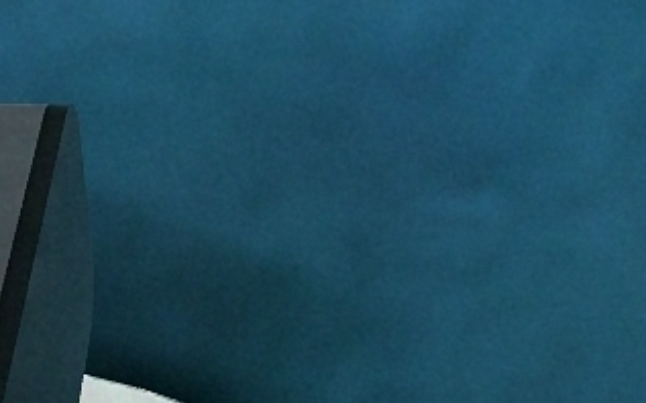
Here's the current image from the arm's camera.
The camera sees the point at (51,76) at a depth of 19 cm.
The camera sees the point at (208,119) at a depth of 20 cm.
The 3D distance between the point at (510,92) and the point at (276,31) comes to 4 cm.
